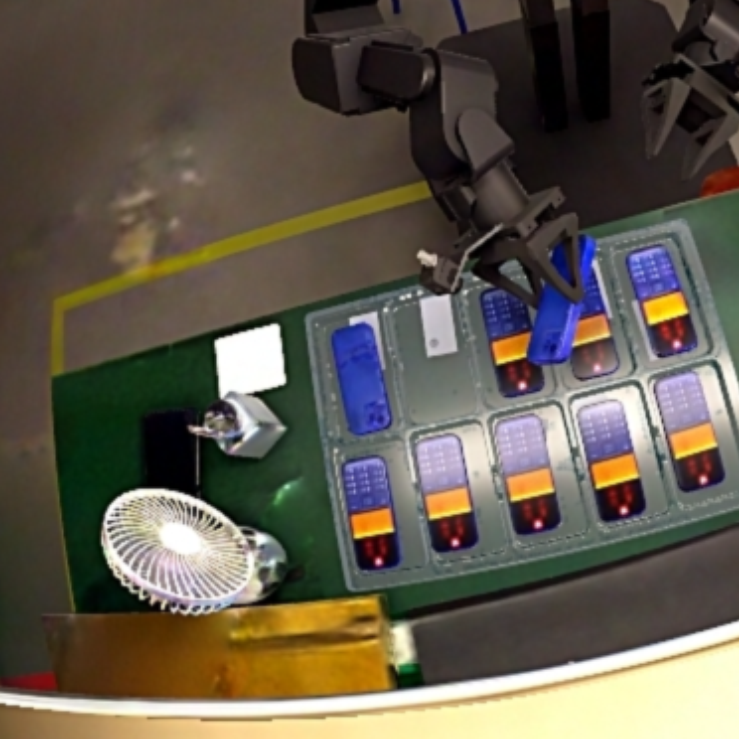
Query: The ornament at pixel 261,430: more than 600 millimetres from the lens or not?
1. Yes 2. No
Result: 1.
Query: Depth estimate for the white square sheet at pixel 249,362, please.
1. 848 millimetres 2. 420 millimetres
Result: 1.
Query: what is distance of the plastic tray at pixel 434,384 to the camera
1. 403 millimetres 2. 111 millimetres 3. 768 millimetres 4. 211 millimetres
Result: 3.
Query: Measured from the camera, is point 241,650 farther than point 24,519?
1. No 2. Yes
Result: 1.
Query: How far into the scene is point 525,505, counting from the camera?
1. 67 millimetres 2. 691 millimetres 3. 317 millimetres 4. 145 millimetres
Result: 2.
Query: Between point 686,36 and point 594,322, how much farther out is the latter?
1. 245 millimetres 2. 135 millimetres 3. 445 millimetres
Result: 2.
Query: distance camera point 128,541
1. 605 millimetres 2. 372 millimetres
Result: 1.
